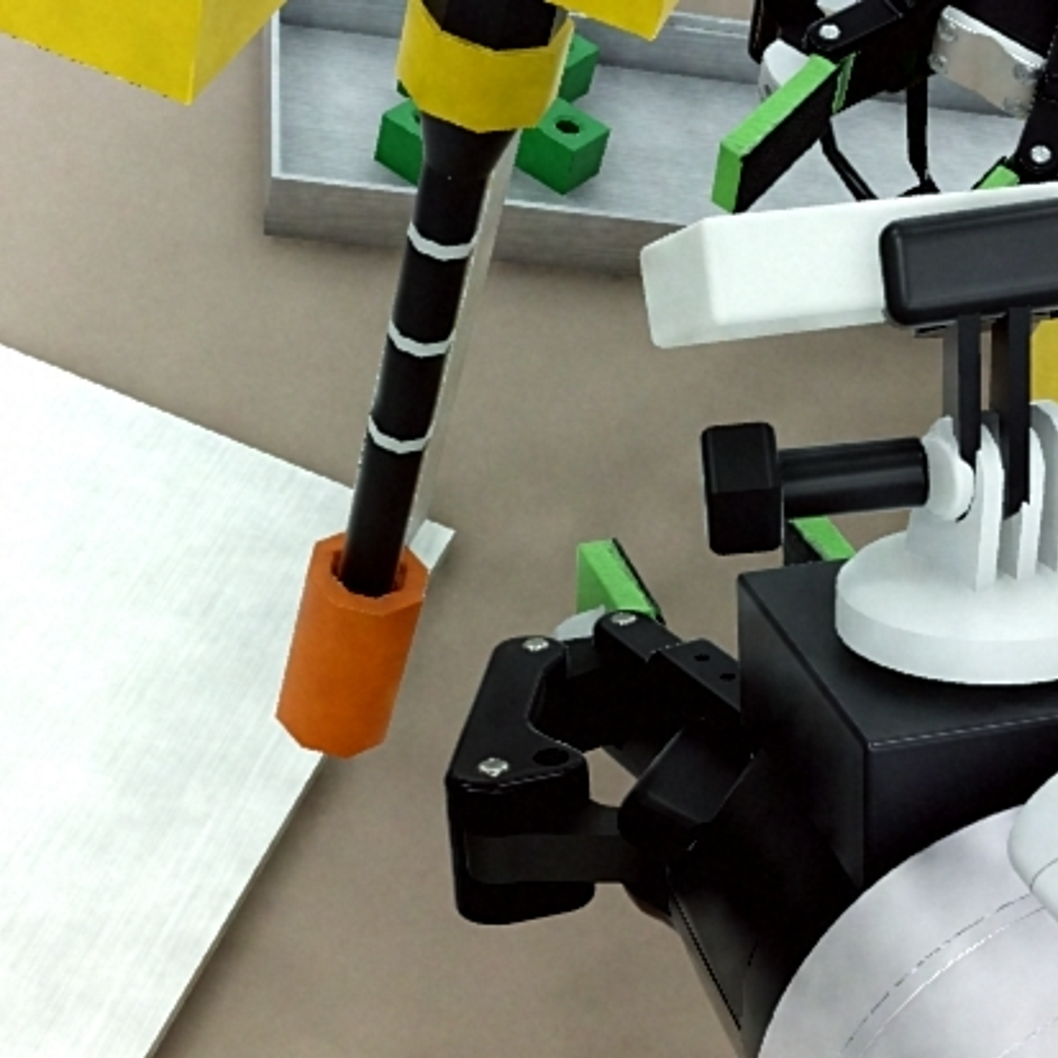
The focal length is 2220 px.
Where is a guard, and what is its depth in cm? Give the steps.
Position in the image: (334, 672)
Edge pixels: (295, 632), (406, 660)
Size in pixels = √((406 − 295)² + (660 − 632)²) = 114 px
Actual size ≈ 2.6 cm
Distance = focal length × actual size / size in pixels = 2220 × 2.6 / 114 = 50.6 cm
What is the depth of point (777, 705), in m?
0.320
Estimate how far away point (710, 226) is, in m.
0.270
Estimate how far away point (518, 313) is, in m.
0.798
